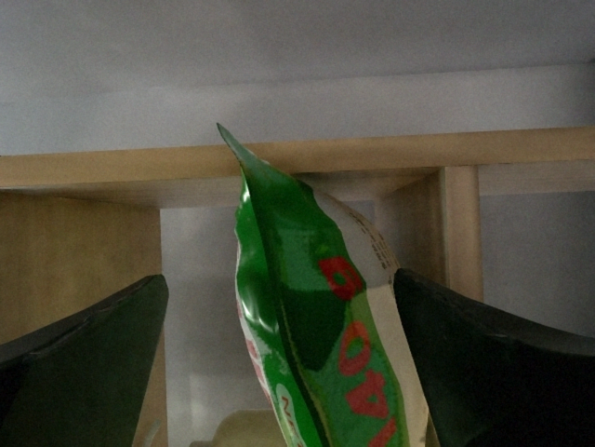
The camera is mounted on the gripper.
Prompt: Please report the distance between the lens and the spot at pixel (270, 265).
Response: ~123 mm

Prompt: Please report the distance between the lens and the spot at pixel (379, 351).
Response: ~158 mm

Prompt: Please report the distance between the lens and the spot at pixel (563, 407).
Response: ~67 mm

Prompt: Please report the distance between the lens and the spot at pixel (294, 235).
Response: ~138 mm

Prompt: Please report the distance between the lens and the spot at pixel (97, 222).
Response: ~263 mm

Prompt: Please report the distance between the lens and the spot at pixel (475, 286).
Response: ~160 mm

